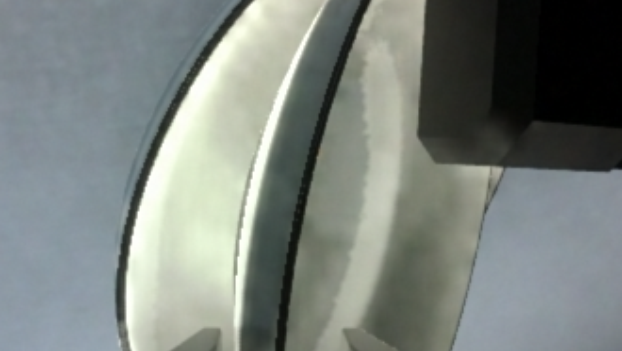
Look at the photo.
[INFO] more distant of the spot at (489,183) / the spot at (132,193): the spot at (489,183)
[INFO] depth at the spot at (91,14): 23.9 cm
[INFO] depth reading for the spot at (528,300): 44.7 cm
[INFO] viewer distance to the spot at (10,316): 33.1 cm
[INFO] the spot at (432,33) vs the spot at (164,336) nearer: the spot at (432,33)
